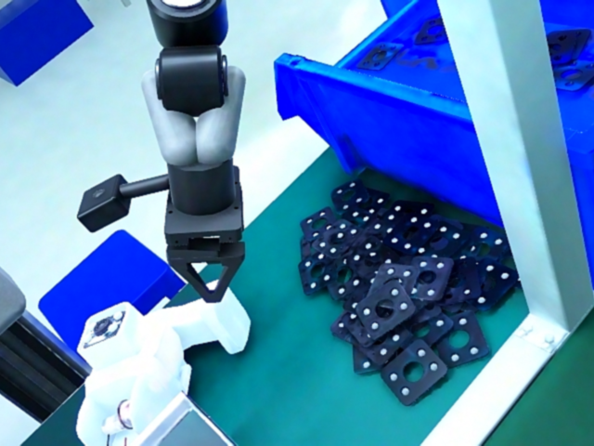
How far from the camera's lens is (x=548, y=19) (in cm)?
82.8

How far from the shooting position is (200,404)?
70.8 cm

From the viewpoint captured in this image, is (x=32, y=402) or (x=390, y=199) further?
(x=32, y=402)

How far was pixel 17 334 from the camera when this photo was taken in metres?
0.893

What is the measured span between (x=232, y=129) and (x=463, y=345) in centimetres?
30.4

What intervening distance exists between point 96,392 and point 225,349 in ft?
0.498

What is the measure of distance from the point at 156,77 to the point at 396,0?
1.282 metres

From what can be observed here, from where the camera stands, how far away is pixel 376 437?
23.50 inches

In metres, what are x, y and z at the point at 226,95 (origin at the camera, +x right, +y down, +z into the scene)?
(-0.057, -0.105, 0.527)

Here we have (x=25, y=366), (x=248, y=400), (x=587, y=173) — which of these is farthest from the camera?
(x=25, y=366)

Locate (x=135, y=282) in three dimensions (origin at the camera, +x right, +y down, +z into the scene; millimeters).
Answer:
(-352, 128, 1392)

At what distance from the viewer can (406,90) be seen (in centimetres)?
61.8

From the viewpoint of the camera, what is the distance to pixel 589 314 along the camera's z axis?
596mm

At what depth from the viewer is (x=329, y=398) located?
0.646 metres

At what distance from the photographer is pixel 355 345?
26.27 inches

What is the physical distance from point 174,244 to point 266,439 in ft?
0.772

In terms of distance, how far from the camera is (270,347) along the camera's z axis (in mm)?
723

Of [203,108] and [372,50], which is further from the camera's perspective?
[372,50]

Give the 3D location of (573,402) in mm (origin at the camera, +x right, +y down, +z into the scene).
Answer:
(232, 151, 547)

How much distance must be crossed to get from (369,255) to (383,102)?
181 millimetres

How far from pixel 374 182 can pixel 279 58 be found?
0.201 m

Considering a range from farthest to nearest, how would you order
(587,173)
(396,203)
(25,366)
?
1. (25,366)
2. (396,203)
3. (587,173)

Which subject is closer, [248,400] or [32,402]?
[248,400]
